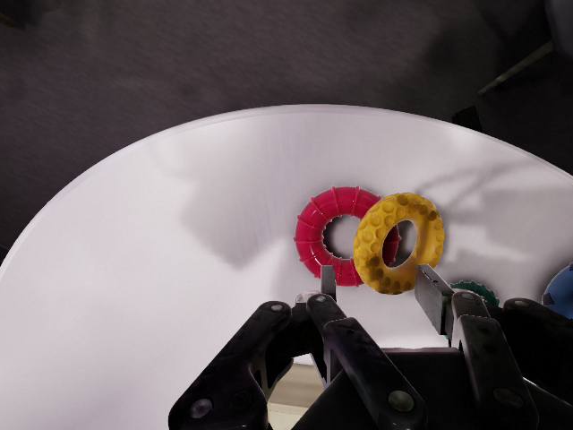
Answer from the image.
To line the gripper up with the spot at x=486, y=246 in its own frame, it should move 0.122 metres to the right and 0.012 metres down.
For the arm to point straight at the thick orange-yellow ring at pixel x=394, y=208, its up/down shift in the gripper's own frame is 0.031 metres up.
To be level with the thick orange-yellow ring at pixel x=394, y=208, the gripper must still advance 0.056 metres.
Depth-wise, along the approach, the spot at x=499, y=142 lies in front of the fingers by 0.092 metres.
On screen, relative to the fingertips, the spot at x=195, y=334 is lower.
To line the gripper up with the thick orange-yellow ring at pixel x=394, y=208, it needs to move 0.025 metres to the right.
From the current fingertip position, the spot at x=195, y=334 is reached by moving 0.169 metres to the left, 0.126 metres down and 0.117 metres forward.
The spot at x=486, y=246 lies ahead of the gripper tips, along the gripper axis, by 0.091 metres.
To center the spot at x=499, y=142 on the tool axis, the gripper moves 0.120 metres to the right and 0.080 metres up.
